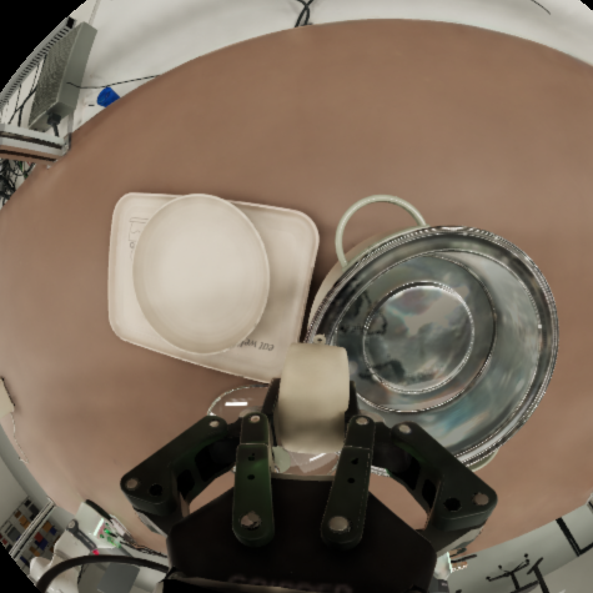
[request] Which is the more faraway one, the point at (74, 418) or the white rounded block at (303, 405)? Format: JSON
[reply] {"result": "point at (74, 418)"}
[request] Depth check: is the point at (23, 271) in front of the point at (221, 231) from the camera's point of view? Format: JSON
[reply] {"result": false}
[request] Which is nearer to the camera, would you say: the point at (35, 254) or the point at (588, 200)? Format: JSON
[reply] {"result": "point at (588, 200)"}
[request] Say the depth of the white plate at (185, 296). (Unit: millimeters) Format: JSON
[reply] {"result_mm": 352}
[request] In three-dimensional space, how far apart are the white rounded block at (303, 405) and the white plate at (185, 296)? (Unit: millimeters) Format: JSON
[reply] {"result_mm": 280}
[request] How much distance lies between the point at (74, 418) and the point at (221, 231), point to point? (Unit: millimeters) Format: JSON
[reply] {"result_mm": 611}
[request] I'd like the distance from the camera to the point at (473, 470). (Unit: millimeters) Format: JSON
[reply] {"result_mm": 222}
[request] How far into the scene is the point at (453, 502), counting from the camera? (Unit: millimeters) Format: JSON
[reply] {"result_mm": 61}
